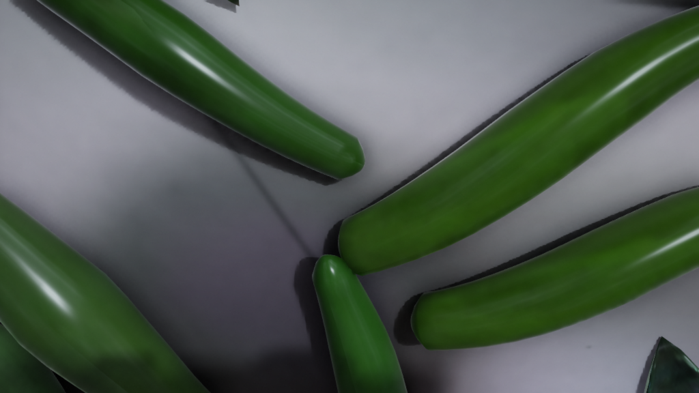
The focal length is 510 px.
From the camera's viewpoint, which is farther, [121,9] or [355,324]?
[355,324]

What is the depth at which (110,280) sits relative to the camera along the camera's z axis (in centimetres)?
15.1

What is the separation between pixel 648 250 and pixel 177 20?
129 mm

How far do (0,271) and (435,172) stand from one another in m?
0.115

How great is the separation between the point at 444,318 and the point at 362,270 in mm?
29

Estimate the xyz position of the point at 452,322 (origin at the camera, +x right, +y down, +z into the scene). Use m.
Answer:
(0.030, 0.036, 0.147)

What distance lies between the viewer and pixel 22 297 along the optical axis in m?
0.133

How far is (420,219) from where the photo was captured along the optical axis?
0.421 feet

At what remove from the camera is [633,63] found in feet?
0.379

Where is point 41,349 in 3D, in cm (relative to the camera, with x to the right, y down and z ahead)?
(-8.2, 4.1, 13.6)

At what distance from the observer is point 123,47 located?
0.113 m

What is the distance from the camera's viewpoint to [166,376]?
6.03 inches

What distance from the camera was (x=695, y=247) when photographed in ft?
0.433

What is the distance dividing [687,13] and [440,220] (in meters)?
0.074

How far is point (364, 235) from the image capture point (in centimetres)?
13.7

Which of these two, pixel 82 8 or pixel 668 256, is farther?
pixel 668 256

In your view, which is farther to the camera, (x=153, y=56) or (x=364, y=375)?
(x=364, y=375)

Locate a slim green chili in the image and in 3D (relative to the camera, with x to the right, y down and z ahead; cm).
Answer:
[343, 301], at (-0.2, 2.9, 14.1)
